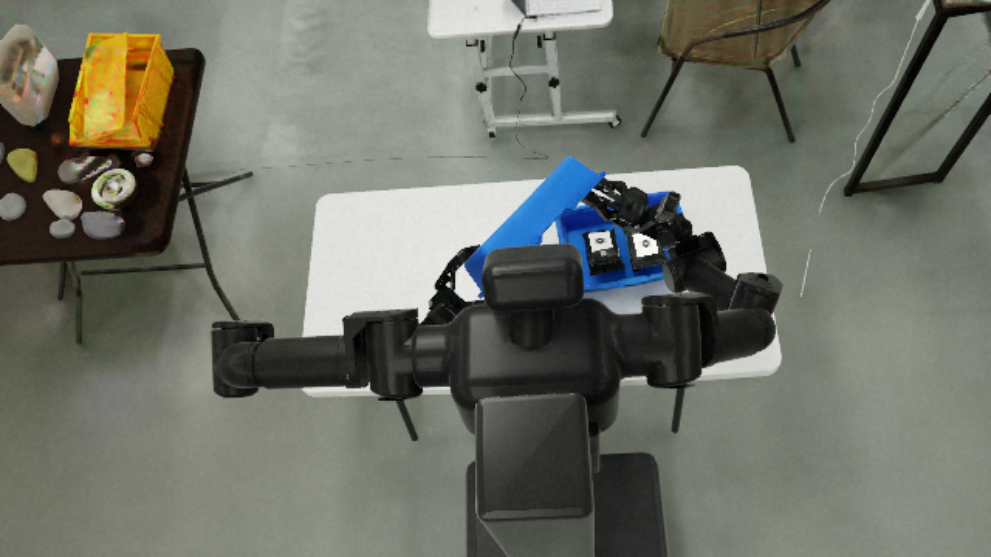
camera proximity the chair near (694,31) vs the side table near (152,231)	The side table
the side table near (152,231)–the chair near (694,31) distance	191 centimetres
3D dist the table near (488,11) to the orange bin near (104,95)	120 centimetres
the orange bin near (104,95) tip-to-tip length	37 centimetres
